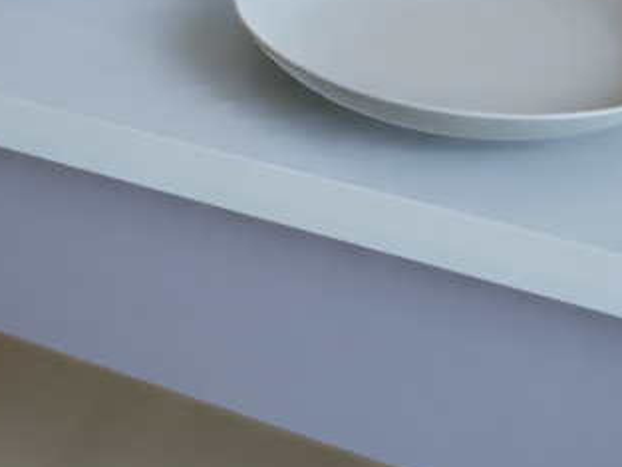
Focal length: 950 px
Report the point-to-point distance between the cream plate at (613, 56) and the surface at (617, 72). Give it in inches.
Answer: 0.6 inches
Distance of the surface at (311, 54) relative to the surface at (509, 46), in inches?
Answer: 3.3 inches
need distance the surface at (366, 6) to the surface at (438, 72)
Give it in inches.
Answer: 2.5 inches
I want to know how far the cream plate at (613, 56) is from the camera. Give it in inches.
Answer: 15.0 inches
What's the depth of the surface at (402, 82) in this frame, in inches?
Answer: 14.2 inches
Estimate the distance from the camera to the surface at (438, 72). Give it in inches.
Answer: 14.5 inches
